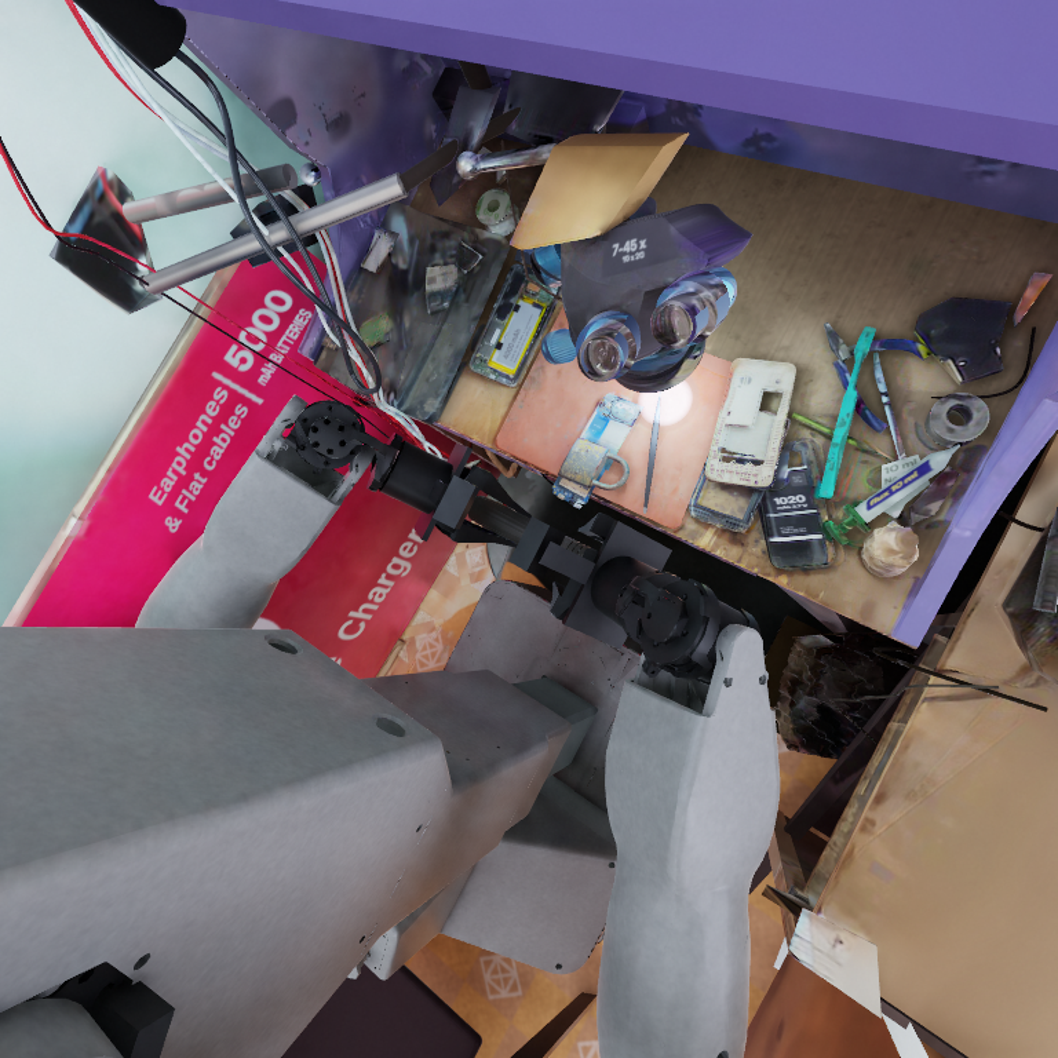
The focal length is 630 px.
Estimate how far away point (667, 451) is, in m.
0.713
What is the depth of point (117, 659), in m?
0.371
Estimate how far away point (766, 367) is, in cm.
67.6
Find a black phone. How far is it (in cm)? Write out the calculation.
Location: (788, 503)
Opposite edges: (781, 454), (803, 565)
Span in the image = √((803 − 781)² + (565 − 454)²) = 113 px
Actual span ≈ 11.9 cm
Depth = focal length × actual span / span in the image = 630 × 11.9 / 113 = 66.3 cm
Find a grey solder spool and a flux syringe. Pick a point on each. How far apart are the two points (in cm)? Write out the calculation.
Grey solder spool: pixel (971, 416), depth ≈ 59.5 cm
Flux syringe: pixel (909, 481), depth ≈ 60.6 cm
Difference in the image plane ≈ 7.9 cm
Depth difference = 60.6 − 59.5 = 1.1 cm
Distance = √(difference in the image plane² + depth difference²) = √(7.9² + 1.1²) = 8.0 cm
